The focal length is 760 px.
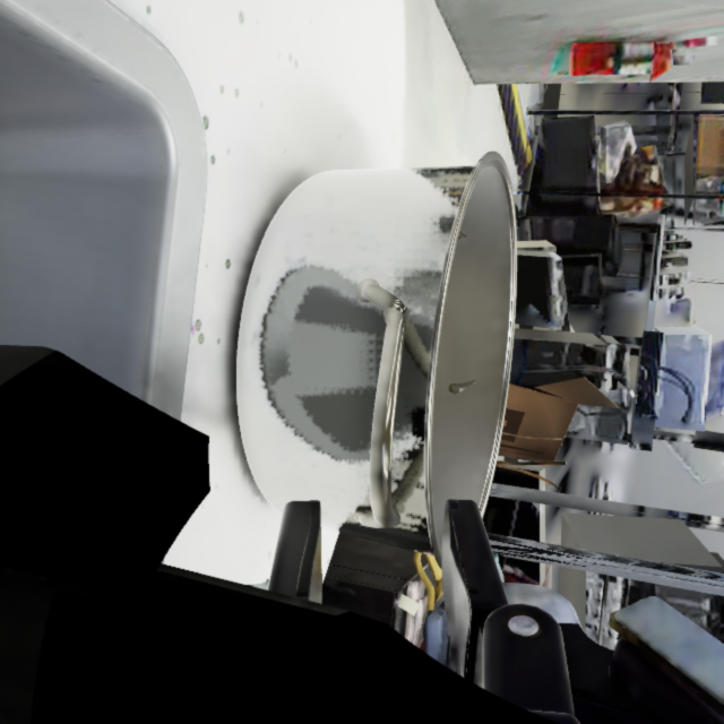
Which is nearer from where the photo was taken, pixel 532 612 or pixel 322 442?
pixel 532 612

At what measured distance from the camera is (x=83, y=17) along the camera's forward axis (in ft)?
0.460

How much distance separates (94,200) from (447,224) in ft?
0.283

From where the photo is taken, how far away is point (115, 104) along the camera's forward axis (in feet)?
0.536

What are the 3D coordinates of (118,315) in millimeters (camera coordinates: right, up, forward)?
(-56, 11, 175)

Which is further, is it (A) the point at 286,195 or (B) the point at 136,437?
(A) the point at 286,195

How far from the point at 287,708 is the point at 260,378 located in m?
0.186

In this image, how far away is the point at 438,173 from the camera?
0.707ft

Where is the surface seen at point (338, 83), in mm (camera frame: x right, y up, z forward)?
(-8, 97, 264)

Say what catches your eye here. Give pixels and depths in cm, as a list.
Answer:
- silver pot [336,384]: 19.3 cm

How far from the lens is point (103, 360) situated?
175 millimetres

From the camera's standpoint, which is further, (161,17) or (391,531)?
(391,531)

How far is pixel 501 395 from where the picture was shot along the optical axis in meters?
0.297

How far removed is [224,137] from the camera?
19.6 centimetres

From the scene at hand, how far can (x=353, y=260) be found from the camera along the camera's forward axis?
0.197 meters

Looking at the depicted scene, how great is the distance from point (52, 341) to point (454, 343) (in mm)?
166

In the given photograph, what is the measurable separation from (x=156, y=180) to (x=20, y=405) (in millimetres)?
165

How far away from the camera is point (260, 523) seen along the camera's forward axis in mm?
241
